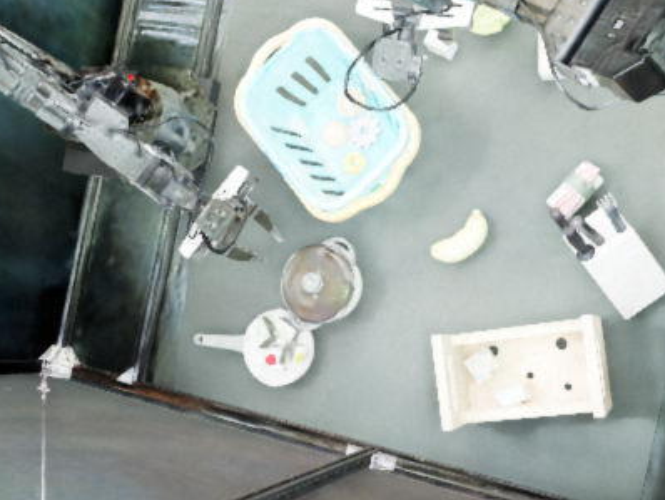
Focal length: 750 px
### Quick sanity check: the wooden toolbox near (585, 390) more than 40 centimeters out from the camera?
yes

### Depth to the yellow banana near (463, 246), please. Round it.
I'd estimate 105 centimeters.

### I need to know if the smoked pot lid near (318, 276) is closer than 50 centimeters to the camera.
no

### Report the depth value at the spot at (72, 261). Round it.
It's 135 centimeters away.

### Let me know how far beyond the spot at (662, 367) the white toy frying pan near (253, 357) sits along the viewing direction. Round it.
23 centimeters.

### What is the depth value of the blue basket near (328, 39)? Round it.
Estimated at 108 centimeters.

